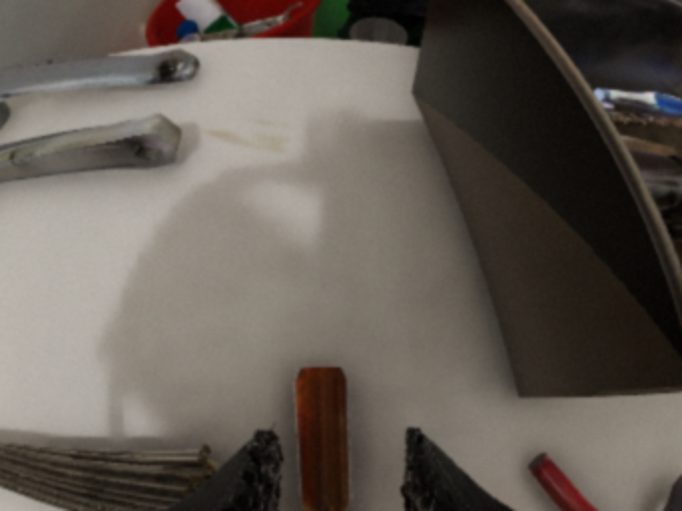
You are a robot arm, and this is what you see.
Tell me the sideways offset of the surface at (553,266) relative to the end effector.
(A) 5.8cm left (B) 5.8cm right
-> B
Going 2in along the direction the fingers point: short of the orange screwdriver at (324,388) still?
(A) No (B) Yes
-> A
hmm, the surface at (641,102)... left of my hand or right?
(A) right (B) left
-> A
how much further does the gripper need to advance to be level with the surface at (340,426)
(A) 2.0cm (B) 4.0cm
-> A
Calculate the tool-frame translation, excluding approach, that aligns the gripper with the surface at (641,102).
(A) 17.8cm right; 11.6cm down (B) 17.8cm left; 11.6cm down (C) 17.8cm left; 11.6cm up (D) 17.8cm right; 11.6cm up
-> D
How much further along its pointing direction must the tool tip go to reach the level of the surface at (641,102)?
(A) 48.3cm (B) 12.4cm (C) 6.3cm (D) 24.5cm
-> B
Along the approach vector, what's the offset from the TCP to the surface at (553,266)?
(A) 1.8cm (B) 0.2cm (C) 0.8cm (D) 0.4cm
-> A
